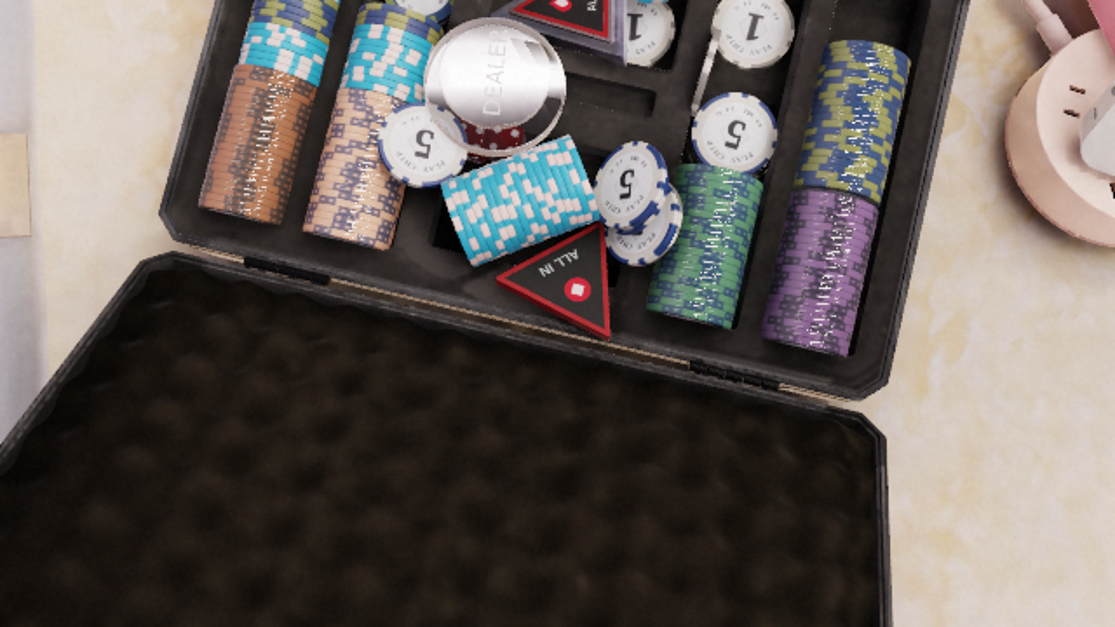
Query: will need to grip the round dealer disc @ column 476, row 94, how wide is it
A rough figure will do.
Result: 6 cm.
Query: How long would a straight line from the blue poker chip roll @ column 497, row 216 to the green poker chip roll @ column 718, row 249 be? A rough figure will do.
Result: 10 cm.
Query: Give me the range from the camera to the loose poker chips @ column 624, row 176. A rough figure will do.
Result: 42 cm.
